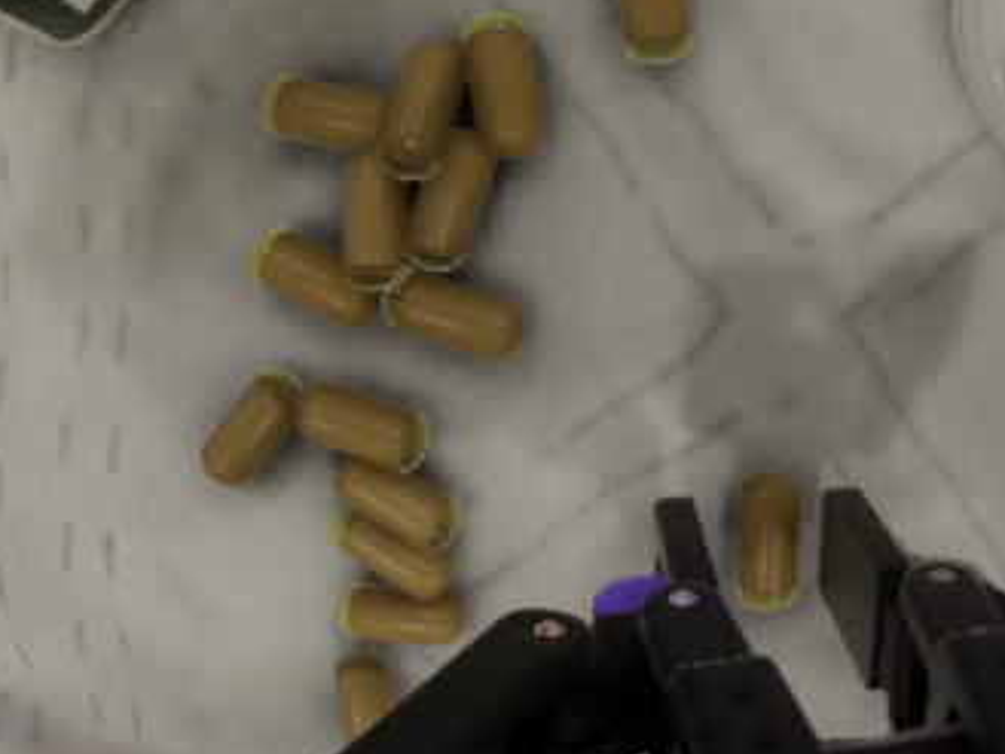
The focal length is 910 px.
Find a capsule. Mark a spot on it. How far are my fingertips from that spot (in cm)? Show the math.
Where the fingertips would meet: pixel (754, 544), depth ≈ 16.8 cm
Capsule: pixel (508, 123), depth ≈ 16.1 cm
Forward = object depth - fingertip depth = 16.1 - 16.8 = -0.7 cm
Right of the fingertips ≈ -4.6 cm
Down from the fingertips ≈ -7.7 cm
Total distance = √(forward² + right² + down²) = √((-0.7)² + (-4.6)² + (-7.7)²) = 9.0 cm
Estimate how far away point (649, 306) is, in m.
0.172
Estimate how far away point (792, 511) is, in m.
0.169
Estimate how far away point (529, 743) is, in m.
0.117
